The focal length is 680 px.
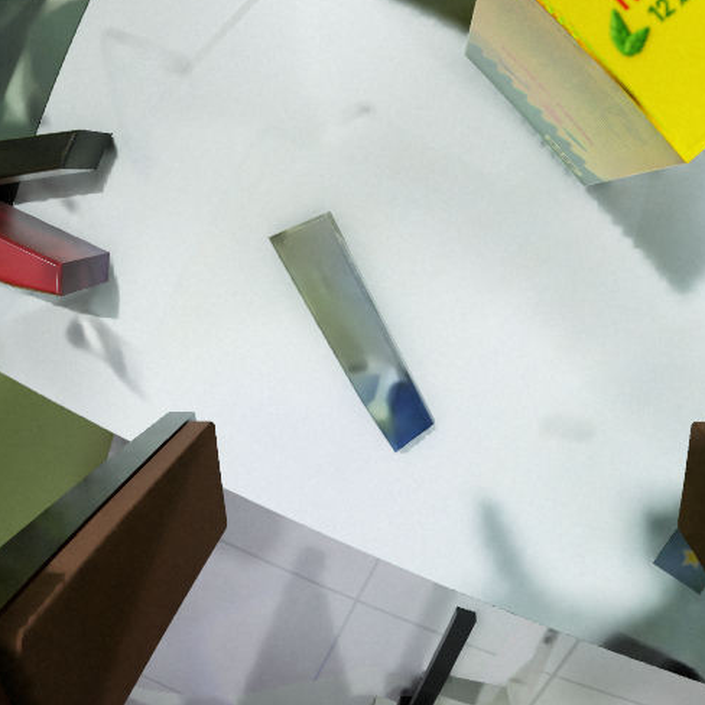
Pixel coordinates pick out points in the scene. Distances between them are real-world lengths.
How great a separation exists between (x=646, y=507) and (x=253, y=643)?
1.082 m

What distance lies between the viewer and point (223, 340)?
10.88 inches

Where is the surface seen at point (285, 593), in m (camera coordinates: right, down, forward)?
(-0.125, 0.421, 1.152)

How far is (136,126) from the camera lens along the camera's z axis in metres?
0.261

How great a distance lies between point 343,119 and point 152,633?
0.730 feet

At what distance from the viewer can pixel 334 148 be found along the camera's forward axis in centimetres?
25.3

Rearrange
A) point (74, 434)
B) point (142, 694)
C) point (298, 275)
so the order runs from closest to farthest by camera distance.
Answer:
1. point (298, 275)
2. point (74, 434)
3. point (142, 694)

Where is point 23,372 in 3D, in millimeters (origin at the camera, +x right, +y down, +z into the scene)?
(-153, 7, 292)

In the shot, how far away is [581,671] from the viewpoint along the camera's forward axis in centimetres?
112.0

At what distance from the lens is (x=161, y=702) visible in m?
1.260

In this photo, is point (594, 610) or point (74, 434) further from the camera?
point (74, 434)

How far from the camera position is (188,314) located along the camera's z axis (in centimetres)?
27.6

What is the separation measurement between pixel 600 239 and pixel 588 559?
140mm

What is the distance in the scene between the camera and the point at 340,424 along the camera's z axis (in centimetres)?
27.8

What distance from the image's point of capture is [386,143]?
251 mm

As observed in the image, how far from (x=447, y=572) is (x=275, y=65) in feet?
0.734

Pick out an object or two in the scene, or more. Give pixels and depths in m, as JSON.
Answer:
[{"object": "flat thin strip", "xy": [345, 327], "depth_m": 0.259}, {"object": "yellow box", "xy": [662, 19], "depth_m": 0.124}]

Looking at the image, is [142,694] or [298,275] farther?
[142,694]
